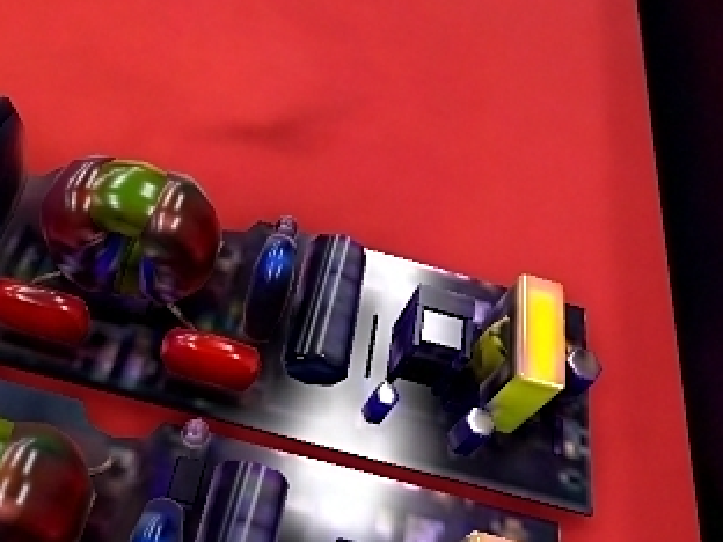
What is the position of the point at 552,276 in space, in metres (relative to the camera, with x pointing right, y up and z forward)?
(0.059, -0.002, 0.237)

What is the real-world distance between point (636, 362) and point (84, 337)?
157mm

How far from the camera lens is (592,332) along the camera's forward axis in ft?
0.751

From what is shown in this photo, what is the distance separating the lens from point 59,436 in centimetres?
13.3

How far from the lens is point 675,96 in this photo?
0.310 m

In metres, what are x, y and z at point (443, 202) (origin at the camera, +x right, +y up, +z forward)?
(0.026, 0.022, 0.242)

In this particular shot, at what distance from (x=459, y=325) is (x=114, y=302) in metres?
0.087

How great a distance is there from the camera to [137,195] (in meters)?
0.158

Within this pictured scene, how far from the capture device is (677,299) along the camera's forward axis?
0.265 meters

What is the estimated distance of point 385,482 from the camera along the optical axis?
7.14 inches

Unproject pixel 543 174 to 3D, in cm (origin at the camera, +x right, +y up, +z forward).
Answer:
(6.1, 3.3, 26.1)

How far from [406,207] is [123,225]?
103mm

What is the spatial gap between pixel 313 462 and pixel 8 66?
15.8cm

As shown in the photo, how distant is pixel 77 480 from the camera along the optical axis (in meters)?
0.132

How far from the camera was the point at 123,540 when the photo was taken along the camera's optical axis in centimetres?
15.8

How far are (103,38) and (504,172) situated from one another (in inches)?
5.65

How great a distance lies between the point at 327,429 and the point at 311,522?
0.023 m

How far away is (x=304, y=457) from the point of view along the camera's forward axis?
17.9 centimetres
